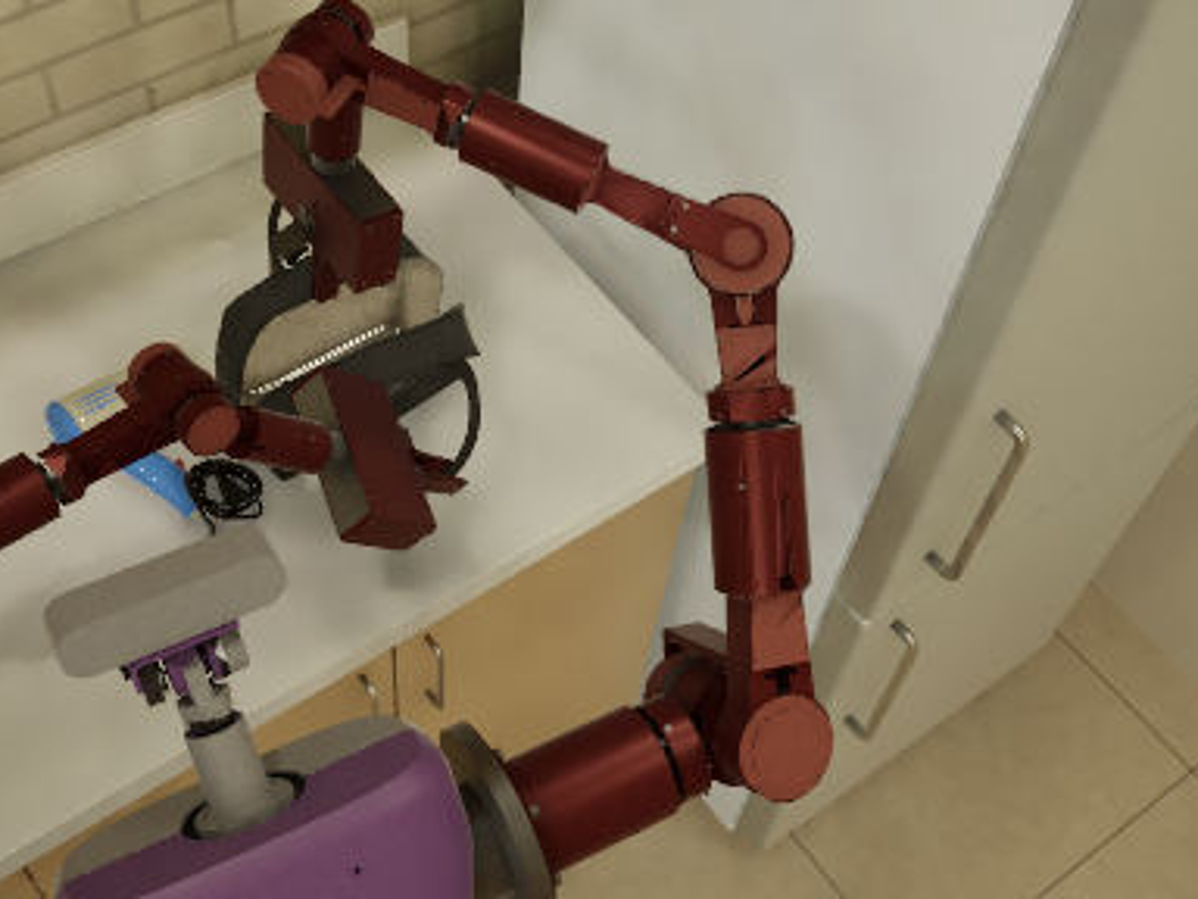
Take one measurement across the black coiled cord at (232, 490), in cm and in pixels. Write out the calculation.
Real span ≈ 7.3 cm
Opposite edges: (190, 490), (262, 490)
Span in pixels = 262 - 190 = 72 px
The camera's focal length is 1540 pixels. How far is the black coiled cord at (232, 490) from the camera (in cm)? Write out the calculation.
Distance = focal length * real span / span in pixels = 1540 * 7.3 / 72 = 156.1 cm
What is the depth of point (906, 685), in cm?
203.9
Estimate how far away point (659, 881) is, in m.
2.280
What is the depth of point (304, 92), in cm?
115.5
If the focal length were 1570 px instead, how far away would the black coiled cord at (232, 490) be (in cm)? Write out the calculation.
Distance = focal length * real span / span in pixels = 1570 * 7.3 / 72 = 159.2 cm
